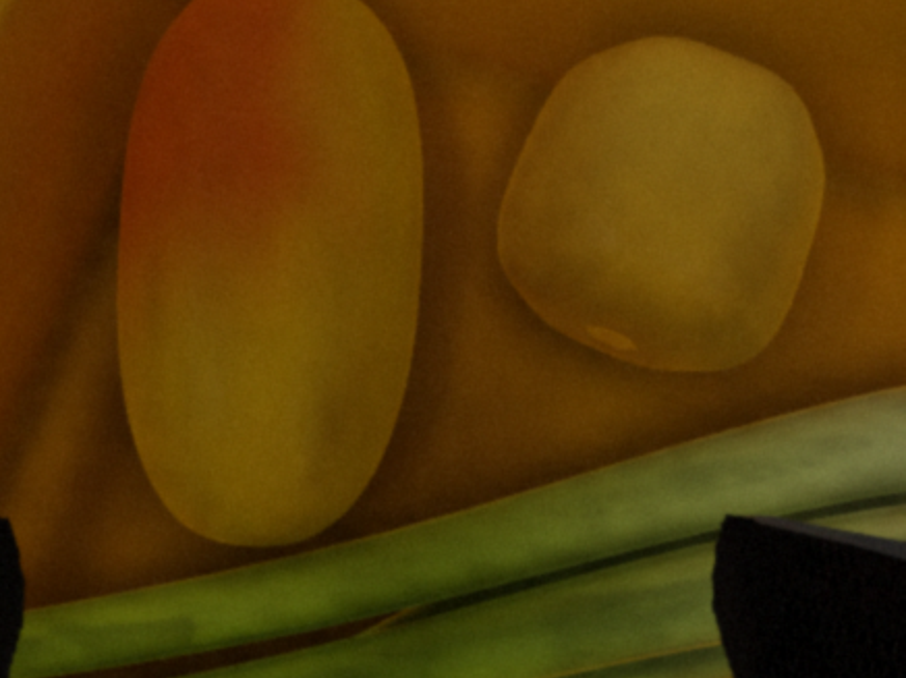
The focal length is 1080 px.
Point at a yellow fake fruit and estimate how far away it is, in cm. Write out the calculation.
Pixel: (670, 183)
Edge pixels: (607, 354), (723, 51)
Size in pixels = √((723 - 607)² + (354 - 51)²) = 324 px
Actual size ≈ 6.4 cm
Distance = focal length × actual size / size in pixels = 1080 × 6.4 / 324 = 21.3 cm
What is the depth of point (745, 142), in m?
0.201
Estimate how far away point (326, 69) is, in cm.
20.6
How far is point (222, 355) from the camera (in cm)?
18.9
